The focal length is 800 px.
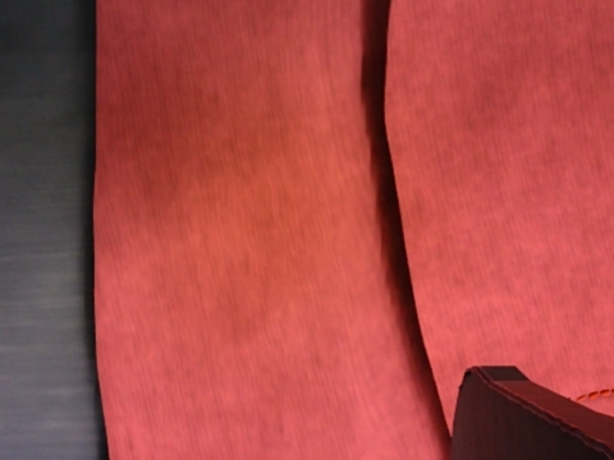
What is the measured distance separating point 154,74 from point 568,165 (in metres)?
0.07

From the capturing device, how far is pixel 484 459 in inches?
2.77

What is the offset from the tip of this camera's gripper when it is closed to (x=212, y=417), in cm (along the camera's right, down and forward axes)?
(-0.5, 0.9, 4.7)

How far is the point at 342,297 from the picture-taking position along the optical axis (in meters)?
0.13

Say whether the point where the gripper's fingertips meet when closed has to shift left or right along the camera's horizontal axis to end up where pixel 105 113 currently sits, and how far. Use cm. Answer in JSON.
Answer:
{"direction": "left", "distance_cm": 2.3}

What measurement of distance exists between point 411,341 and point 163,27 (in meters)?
0.07

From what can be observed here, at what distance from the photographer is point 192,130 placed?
12.9cm

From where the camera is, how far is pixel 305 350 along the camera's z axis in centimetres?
13.0

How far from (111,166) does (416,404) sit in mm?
64

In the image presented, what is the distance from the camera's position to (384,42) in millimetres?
132

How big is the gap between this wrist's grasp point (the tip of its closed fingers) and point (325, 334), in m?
0.05

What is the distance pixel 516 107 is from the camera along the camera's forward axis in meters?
0.13

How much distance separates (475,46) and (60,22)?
0.230 feet

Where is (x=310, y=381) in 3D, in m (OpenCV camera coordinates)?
(0.001, 0.025, 0.130)

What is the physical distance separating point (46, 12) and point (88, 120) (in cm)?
2.0

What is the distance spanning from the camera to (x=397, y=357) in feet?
0.44

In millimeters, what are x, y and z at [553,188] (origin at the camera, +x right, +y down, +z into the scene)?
(39, -7, 129)

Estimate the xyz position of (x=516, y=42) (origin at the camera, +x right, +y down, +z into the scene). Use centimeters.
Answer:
(3.3, -3.0, 12.9)

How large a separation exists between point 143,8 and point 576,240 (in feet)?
0.26

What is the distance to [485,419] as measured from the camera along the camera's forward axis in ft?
0.23

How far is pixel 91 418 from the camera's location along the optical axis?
13.8cm
